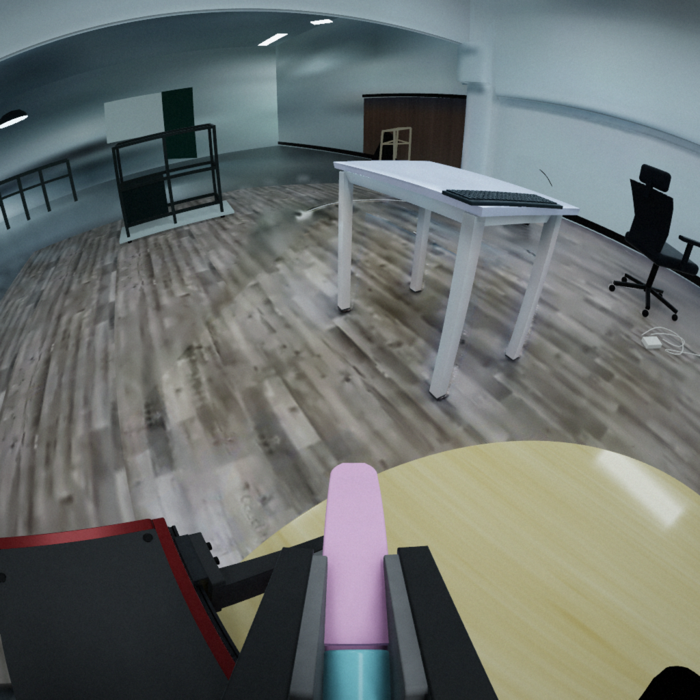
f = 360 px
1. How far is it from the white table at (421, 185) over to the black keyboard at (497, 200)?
It comes to 259 millimetres.
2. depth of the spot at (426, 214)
Maybe 1761 millimetres.
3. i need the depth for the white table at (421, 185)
Its depth is about 1041 millimetres.
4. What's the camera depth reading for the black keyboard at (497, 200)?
The camera is 900 millimetres from the black keyboard at (497, 200).
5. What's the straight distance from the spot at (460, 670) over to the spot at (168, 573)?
Looks like 122 millimetres.
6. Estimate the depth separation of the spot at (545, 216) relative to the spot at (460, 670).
Something like 1083 millimetres.
